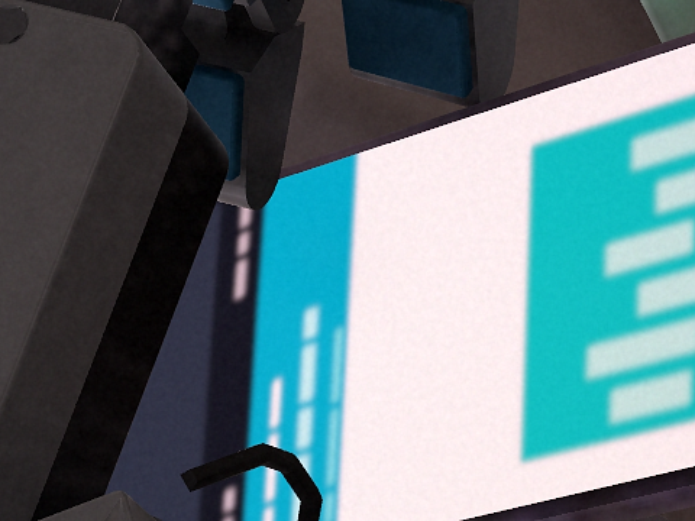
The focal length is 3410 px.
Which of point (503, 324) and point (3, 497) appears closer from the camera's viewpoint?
point (3, 497)

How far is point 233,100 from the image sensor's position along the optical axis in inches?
21.74

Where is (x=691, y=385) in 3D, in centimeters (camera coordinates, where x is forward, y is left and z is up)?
(50.5, -5.1, -1.9)

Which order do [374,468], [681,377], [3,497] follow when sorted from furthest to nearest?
1. [374,468]
2. [681,377]
3. [3,497]

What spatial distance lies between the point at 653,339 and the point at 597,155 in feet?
0.117

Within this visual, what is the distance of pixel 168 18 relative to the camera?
44.5 centimetres

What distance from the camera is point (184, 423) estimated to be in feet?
1.897

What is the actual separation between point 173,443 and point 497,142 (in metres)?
0.079

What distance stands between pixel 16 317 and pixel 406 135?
6.29 inches

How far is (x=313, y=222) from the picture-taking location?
573 mm

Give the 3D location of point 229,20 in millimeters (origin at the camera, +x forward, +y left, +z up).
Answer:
(558, 19, 39)

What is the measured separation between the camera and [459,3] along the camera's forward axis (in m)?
0.546

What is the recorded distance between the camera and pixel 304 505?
42.5cm

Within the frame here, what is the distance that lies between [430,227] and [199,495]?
0.061 metres

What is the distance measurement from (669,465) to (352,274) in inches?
3.17

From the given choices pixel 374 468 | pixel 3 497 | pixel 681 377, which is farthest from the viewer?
pixel 374 468

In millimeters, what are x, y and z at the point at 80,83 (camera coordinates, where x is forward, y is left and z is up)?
(425, 33, 22)

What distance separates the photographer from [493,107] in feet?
1.815

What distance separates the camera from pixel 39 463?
0.425 meters

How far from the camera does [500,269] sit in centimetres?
53.9

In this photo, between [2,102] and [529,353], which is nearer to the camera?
[2,102]

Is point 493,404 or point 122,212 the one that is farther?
point 493,404

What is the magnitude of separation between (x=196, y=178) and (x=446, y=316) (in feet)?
0.342
